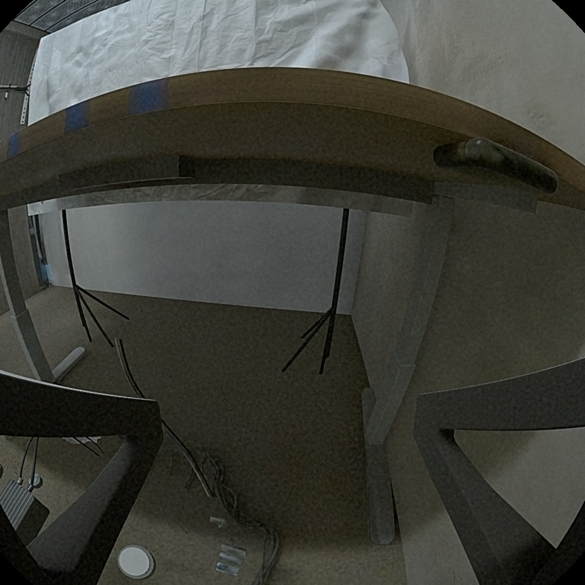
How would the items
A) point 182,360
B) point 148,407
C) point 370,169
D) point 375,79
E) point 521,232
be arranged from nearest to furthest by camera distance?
point 148,407
point 375,79
point 521,232
point 370,169
point 182,360

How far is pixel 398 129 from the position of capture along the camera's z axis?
0.502 ft

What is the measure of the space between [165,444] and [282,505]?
17.17 inches

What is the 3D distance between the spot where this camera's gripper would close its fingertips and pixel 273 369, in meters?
1.183

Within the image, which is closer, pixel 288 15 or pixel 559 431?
pixel 559 431

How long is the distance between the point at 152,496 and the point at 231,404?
1.589 ft

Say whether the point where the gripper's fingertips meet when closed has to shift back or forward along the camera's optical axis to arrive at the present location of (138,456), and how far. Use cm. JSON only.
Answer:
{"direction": "back", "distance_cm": 1.7}

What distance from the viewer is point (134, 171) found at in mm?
374

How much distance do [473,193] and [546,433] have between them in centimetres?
37.9

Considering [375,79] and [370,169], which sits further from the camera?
[370,169]

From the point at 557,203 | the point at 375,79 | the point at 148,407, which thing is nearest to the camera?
the point at 148,407

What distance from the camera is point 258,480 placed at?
68.1cm

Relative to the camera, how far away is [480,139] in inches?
4.49

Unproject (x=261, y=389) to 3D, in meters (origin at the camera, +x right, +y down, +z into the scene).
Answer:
(-0.131, 0.407, 1.077)

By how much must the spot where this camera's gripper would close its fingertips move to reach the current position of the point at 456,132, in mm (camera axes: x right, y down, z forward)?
(103, -138, 52)

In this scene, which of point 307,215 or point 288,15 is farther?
point 307,215

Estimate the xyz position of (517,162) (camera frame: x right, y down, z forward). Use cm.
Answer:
(14.0, -8.1, 11.2)

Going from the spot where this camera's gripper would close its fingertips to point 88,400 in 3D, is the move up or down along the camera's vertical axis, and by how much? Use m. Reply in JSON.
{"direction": "up", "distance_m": 0.017}

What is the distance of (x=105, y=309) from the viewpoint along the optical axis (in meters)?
1.566

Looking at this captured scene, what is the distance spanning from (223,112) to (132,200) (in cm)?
94.2

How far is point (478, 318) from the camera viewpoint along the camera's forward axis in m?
0.436

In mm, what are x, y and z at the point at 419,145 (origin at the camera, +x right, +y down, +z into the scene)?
(108, -125, 189)

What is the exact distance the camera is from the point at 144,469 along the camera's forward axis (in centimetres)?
5.6

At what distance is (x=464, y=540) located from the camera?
33 millimetres

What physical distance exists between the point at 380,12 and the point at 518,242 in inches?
38.03

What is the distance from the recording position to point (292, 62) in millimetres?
667

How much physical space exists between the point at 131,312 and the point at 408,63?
6.689 feet
